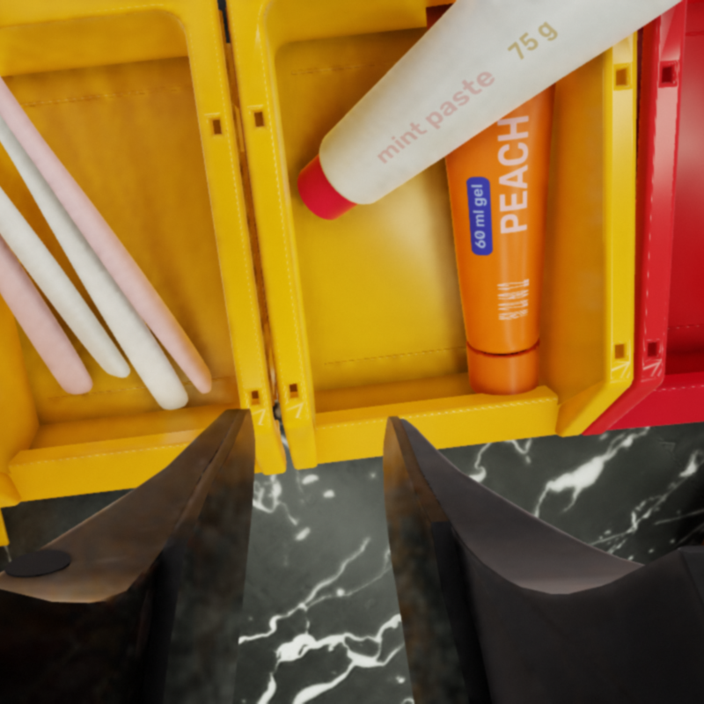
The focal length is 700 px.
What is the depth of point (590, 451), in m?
0.330
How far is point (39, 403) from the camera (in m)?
0.308
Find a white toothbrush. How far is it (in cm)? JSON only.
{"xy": [110, 358], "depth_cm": 28.7}
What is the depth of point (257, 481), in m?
0.326
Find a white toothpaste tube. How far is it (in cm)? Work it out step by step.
Location: (512, 62)
Endpoints: (450, 7), (516, 108)
Size in pixels = √((516 - 450)² + (108 - 7)²) = 121 px
Actual size ≈ 3.7 cm
Depth = focal length × actual size / size in pixels = 700 × 3.7 / 121 = 21.4 cm
